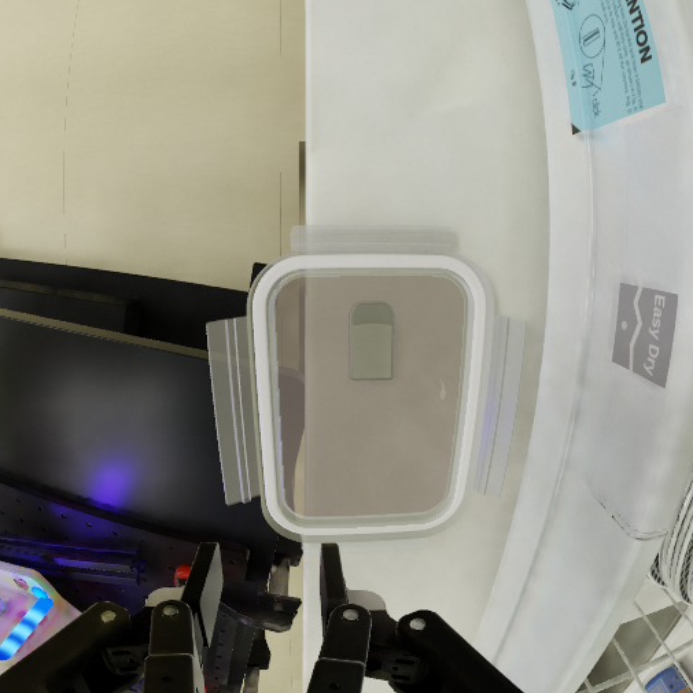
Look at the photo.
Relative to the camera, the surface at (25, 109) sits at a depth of 84.2 cm.
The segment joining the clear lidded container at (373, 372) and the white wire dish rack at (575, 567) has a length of 14.4 cm.
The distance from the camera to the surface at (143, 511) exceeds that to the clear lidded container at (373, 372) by 6.5 cm.
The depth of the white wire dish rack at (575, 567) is 15.1 cm.
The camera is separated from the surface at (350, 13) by 18.4 cm.
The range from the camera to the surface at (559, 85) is 15.2 cm.
